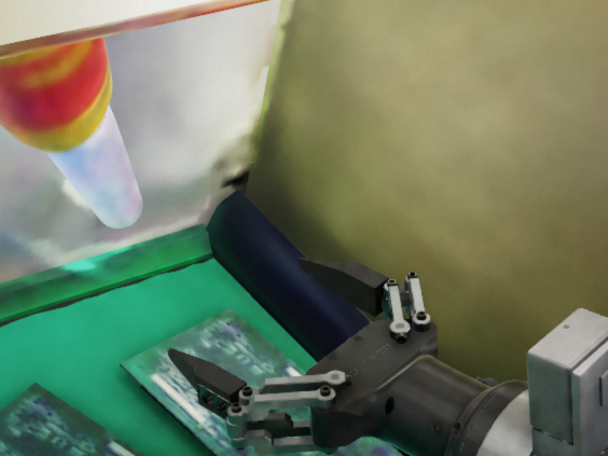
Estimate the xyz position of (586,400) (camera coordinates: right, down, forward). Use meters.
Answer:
(0.122, 0.074, 0.614)

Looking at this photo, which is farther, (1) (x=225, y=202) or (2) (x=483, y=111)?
(1) (x=225, y=202)

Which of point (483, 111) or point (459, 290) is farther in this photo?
point (459, 290)

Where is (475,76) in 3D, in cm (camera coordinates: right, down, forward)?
(10.2, -9.0, 84.5)

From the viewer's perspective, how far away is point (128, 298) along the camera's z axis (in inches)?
37.88

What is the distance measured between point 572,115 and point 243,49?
0.263 metres

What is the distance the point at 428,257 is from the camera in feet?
3.033

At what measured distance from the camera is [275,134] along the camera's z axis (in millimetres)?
1008

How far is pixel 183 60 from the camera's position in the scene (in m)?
0.934

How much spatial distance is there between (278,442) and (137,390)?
0.636 ft

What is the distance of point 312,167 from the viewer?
98.8 centimetres

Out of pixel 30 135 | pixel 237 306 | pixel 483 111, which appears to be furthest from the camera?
pixel 237 306

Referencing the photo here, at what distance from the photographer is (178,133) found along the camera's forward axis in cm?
96.8

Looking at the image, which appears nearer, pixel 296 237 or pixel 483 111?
pixel 483 111

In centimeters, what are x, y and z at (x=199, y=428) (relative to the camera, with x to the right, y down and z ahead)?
(-6.3, 12.1, 86.5)

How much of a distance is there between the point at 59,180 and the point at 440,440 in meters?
0.344

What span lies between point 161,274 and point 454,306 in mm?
208

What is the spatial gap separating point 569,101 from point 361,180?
19.6cm

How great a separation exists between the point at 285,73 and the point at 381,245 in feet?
0.449

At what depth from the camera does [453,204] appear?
89.2 centimetres

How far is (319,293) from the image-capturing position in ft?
3.197

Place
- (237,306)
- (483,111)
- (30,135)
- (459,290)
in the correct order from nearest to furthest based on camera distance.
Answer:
(30,135) < (483,111) < (459,290) < (237,306)

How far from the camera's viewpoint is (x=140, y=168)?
96.1cm
